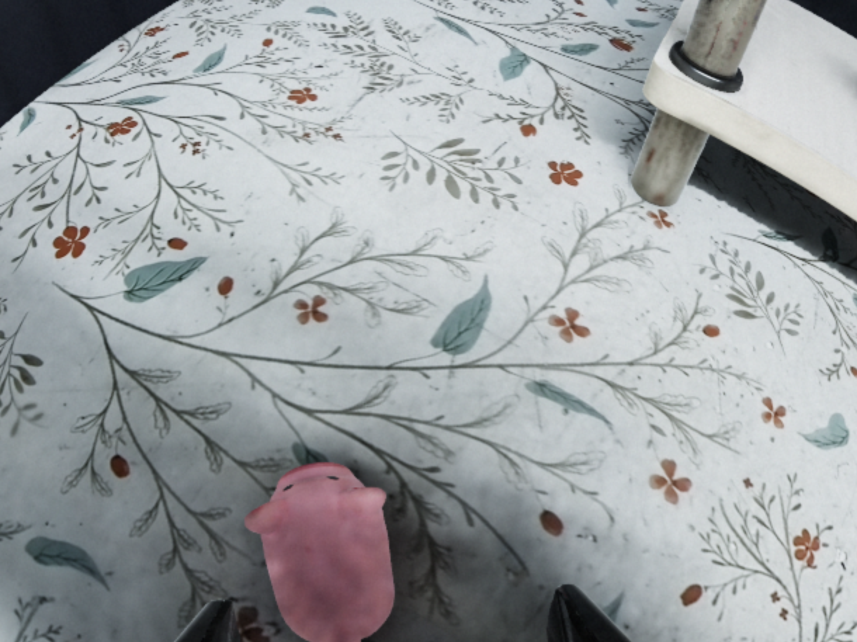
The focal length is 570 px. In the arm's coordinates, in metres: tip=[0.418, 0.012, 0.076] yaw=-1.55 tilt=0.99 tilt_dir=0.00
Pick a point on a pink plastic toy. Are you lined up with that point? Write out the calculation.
Pink plastic toy: pixel (350, 549)
Going straight down, the gripper lands at: (390, 634)
Offset right in the picture ≈ -0.009 m
Offset up in the picture ≈ 0.019 m
Picture right, in the arm's axes = (cos(yaw), sin(yaw)) = (cos(-1.55), sin(-1.55)) = (0.021, -1.000)
Picture up, in the arm's axes = (-sin(yaw), cos(yaw)) = (1.000, 0.021)
Move = offset right * picture right + offset up * picture up = -0.009 * (0.021, -1.000) + 0.019 * (1.000, 0.021) = (0.019, 0.009) m
New position = tip + move = (0.418, 0.012) + (0.019, 0.009) = (0.437, 0.021) m
Distance to move = sqrt(0.019^2 + 0.009^2) = 0.021 m
Lined up (within 0.02 m)? 0.021 >= 0.02, so no
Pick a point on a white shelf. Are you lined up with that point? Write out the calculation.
White shelf: pixel (764, 79)
Going straight down, the gripper lands at: (390, 634)
Offset right in the picture ≈ 0.151 m
Offset up in the picture ≈ 0.171 m
Picture right, in the arm's axes = (cos(yaw), sin(yaw)) = (cos(-1.55), sin(-1.55)) = (0.021, -1.000)
Picture up, in the arm's axes = (-sin(yaw), cos(yaw)) = (1.000, 0.021)
Move = offset right * picture right + offset up * picture up = 0.151 * (0.021, -1.000) + 0.171 * (1.000, 0.021) = (0.174, -0.147) m
New position = tip + move = (0.418, 0.012) + (0.174, -0.147) = (0.592, -0.135) m
Distance to move = sqrt(0.174^2 + (-0.147)^2) = 0.228 m
Lined up (within 0.02 m)? 0.228 >= 0.02, so no
